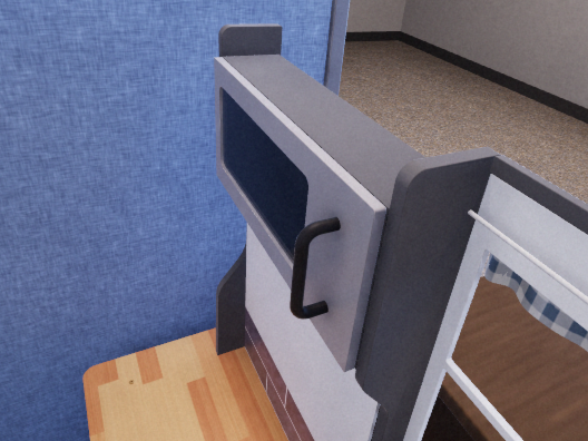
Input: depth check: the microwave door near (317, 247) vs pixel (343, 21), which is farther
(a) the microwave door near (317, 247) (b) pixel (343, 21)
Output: (b)
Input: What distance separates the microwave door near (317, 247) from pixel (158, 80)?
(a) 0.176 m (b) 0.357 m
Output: (b)
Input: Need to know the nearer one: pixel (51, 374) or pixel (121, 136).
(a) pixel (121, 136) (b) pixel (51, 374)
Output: (a)
